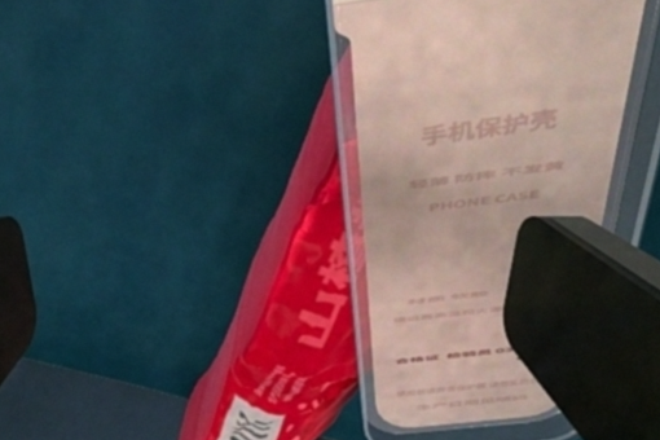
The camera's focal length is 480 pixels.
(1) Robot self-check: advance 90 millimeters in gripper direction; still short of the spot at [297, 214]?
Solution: No
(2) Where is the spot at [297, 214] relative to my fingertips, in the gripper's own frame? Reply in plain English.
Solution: The hand-frame displacement from the fingertips to the spot at [297, 214] is 9 millimeters right, 14 millimeters down and 59 millimeters forward.
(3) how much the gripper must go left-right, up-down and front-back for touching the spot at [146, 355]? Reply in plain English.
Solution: Getting the fingertips onto the spot at [146, 355] requires moving 56 millimeters left, 111 millimeters down and 122 millimeters forward.
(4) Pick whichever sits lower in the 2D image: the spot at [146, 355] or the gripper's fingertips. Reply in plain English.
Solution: In the 2D image, the spot at [146, 355] appears lower than the gripper's fingertips.
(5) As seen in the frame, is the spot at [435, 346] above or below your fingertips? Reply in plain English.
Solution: In the frame, the spot at [435, 346] is below the fingertips.
